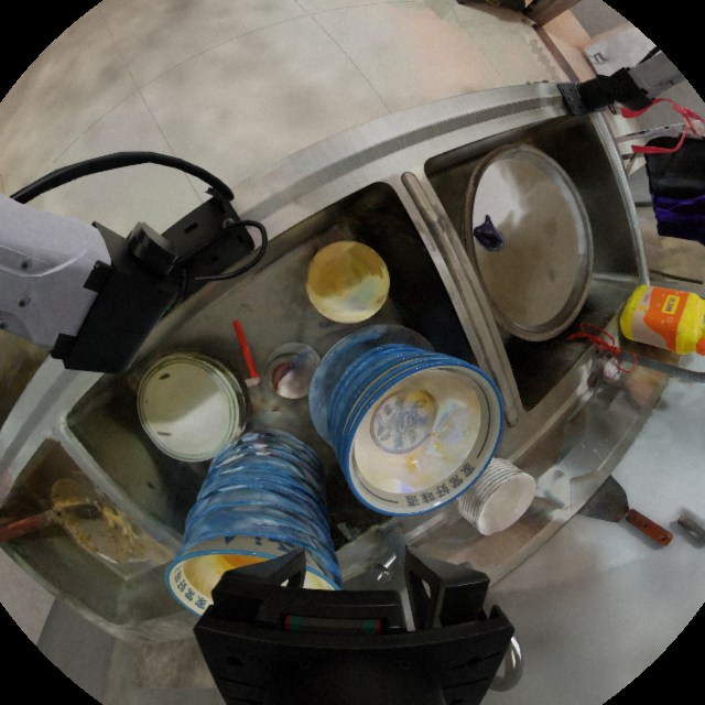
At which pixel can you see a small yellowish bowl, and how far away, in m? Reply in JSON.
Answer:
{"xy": [353, 283], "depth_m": 0.436}

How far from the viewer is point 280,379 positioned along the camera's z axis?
51.1 cm

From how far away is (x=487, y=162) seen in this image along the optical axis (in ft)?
1.289

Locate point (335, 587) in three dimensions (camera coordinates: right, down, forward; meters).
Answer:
(-0.017, 0.240, 0.237)

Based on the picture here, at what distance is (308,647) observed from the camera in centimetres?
5.4

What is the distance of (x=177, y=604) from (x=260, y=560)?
366mm

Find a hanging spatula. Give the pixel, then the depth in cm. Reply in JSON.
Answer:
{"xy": [607, 497], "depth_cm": 30.6}

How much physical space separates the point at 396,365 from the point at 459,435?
157 mm

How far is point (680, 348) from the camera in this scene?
31.5 cm

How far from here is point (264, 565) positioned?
4.11 inches

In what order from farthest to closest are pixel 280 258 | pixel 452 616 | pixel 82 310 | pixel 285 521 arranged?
pixel 280 258 → pixel 285 521 → pixel 82 310 → pixel 452 616

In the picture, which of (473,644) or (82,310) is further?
(82,310)

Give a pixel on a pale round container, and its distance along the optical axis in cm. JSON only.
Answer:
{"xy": [188, 426], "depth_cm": 43.5}

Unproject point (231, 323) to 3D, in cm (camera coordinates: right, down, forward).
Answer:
(-20.3, -4.9, 47.2)

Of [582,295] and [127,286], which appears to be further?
[582,295]

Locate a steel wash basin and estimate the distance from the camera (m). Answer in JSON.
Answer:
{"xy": [523, 285], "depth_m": 0.499}

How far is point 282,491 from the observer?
1.039 feet

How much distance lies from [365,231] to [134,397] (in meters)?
0.477

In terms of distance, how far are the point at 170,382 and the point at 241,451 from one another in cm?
16.5

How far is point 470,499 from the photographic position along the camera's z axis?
0.350 m

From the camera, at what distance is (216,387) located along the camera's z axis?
437mm
